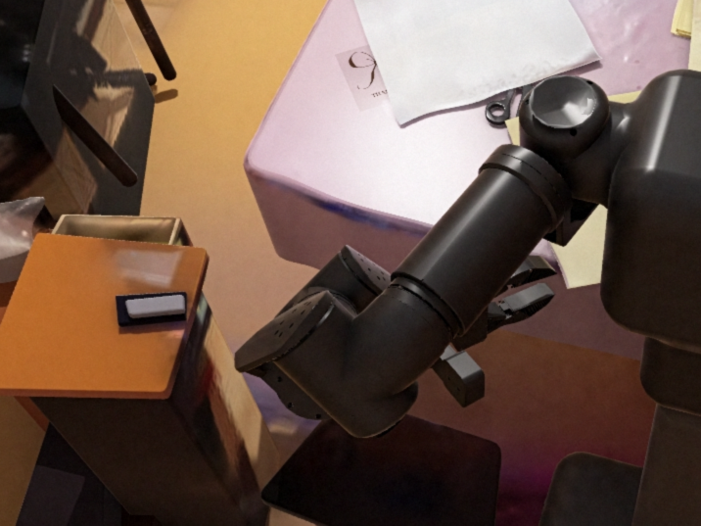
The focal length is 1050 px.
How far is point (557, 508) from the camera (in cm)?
172.6
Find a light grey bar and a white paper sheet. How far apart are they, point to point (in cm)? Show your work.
Light grey bar: pixel (146, 305), depth ≈ 144.1 cm
White paper sheet: pixel (427, 19), depth ≈ 169.0 cm
Offset across the image ≈ 57.1 cm
Depth offset = 169.0 - 144.1 = 24.9 cm
Total distance = sqrt(offset across the image^2 + depth offset^2) = sqrt(57.1^2 + 24.9^2) = 62.3 cm
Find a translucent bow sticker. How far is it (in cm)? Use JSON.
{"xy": [369, 73], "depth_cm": 162.3}
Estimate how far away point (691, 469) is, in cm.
129.8
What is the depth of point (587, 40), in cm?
164.3
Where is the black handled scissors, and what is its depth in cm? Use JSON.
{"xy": [501, 121], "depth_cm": 155.0}
